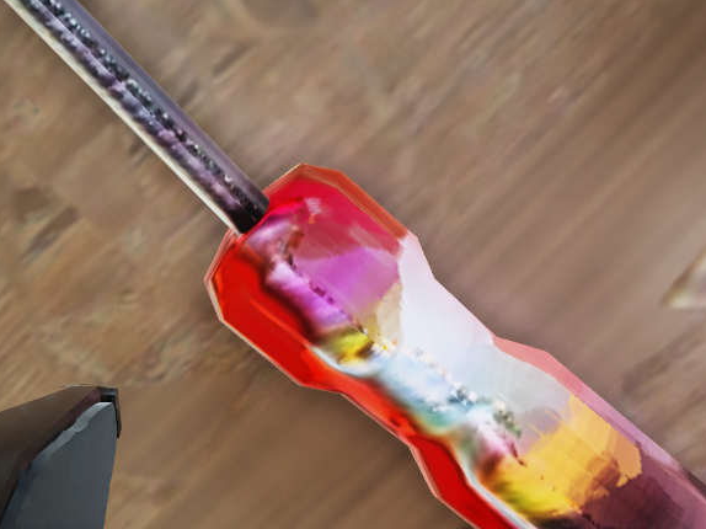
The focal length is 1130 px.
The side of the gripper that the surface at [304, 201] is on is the left.
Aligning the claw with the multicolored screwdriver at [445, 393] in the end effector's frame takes 0.004 meters right and 0.015 meters down.
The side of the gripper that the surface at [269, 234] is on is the left.
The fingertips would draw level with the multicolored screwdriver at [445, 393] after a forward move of 0.026 meters.
